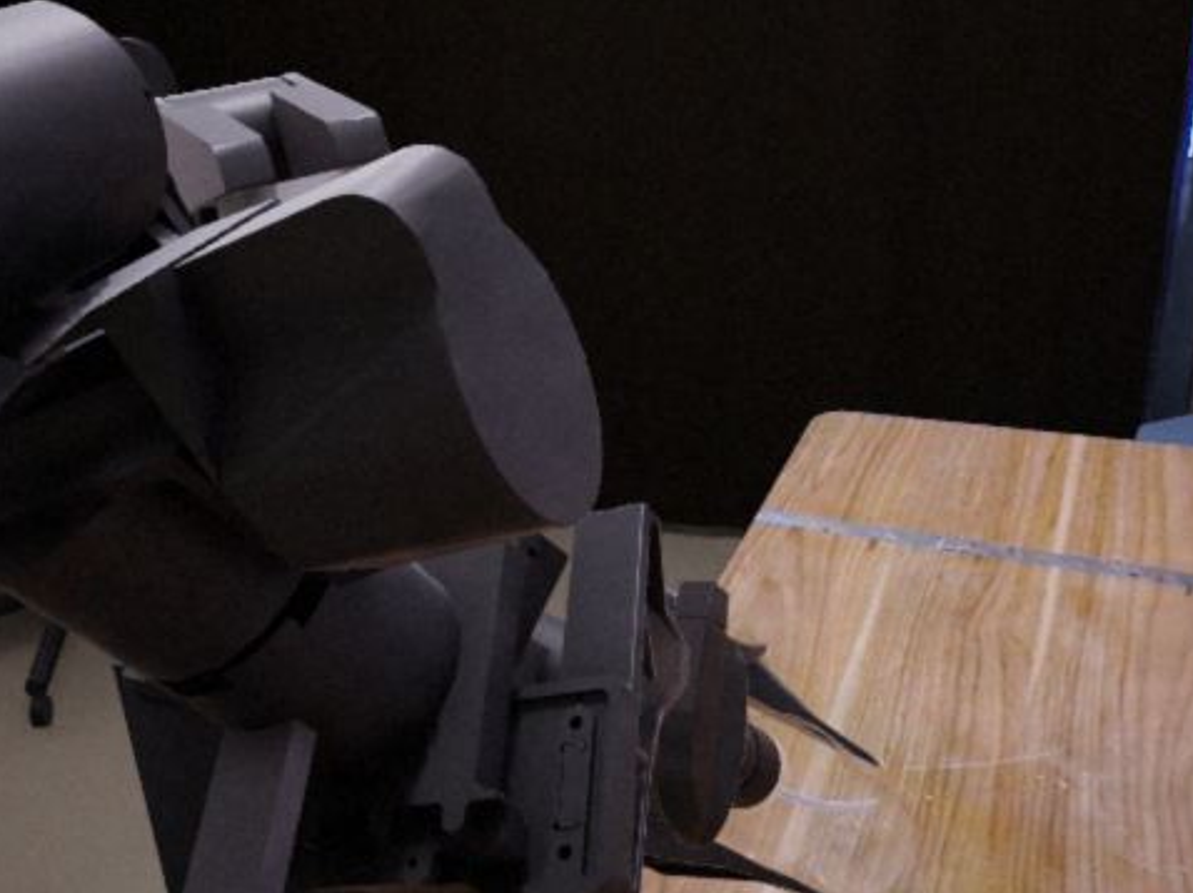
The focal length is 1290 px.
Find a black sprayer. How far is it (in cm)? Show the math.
Location: (740, 759)
Endpoints: (718, 586), (718, 830)
Apparent size = 830 − 586 = 244 px
Actual size ≈ 8.7 cm
Depth = focal length × actual size ÷ apparent size = 1290 × 8.7 ÷ 244 = 46.0 cm
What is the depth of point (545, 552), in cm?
52.1
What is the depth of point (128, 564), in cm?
23.9
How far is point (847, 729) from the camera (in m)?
0.773
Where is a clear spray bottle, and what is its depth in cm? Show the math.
Location: (837, 811)
Endpoints: (787, 875), (848, 751)
Apparent size = √((848 − 787)² + (875 − 751)²) = 138 px
Actual size ≈ 5.6 cm
Depth = focal length × actual size ÷ apparent size = 1290 × 5.6 ÷ 138 = 52.3 cm
